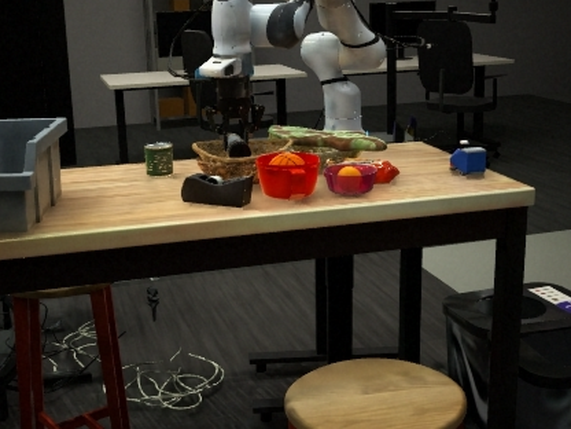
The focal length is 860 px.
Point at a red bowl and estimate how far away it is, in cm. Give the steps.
Pixel: (302, 184)
Opposite edges: (258, 176), (317, 176)
Apparent size = 317 - 258 = 59 px
Physical size ≈ 12.7 cm
Distance = focal length · physical size / apparent size = 860 · 12.7 / 59 = 185.1 cm
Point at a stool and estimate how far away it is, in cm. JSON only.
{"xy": [25, 307], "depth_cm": 231.4}
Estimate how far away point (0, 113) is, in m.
2.900
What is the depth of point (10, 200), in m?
1.620
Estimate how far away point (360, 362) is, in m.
1.831
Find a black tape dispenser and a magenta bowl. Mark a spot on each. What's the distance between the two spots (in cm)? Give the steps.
Black tape dispenser: at (243, 186), depth ≈ 177.5 cm
Magenta bowl: at (346, 184), depth ≈ 185.8 cm
Difference in the image plane ≈ 21.9 cm
Depth difference = 185.8 - 177.5 = 8.3 cm
Total distance = √(difference in the image plane² + depth difference²) = √(21.9² + 8.3²) = 23.4 cm
